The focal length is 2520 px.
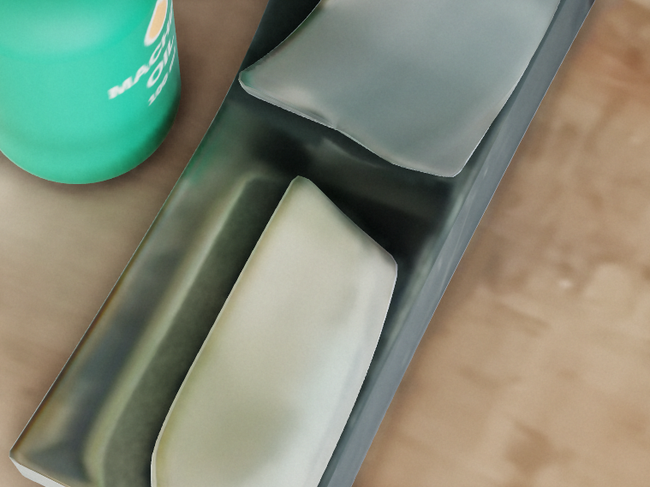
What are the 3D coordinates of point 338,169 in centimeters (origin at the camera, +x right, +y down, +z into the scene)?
(0.3, -1.7, 59.0)

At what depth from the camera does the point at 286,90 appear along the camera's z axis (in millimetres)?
589

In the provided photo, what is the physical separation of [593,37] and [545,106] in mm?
23

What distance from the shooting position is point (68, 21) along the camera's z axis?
0.534 metres

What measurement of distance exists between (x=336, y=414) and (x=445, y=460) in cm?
4.5

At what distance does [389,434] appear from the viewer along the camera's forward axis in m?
0.598

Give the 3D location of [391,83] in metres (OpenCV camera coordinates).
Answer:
(0.016, -0.038, 0.590)

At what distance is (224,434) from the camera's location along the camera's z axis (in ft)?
1.833

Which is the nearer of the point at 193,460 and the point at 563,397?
the point at 193,460

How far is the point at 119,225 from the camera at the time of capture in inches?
24.17

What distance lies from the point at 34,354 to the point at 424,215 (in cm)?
10.0

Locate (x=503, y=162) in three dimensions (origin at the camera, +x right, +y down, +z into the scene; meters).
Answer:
(0.043, -0.020, 0.611)

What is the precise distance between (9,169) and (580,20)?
0.479ft

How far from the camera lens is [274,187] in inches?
23.19

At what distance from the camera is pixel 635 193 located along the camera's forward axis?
61.8 cm

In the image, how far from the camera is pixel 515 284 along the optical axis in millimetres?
610

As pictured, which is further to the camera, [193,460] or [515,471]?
[515,471]

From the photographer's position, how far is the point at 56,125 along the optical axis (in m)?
0.575

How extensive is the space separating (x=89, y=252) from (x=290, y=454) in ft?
0.286

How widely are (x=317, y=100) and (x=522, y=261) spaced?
67 millimetres

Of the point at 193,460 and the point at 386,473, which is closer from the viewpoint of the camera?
the point at 193,460
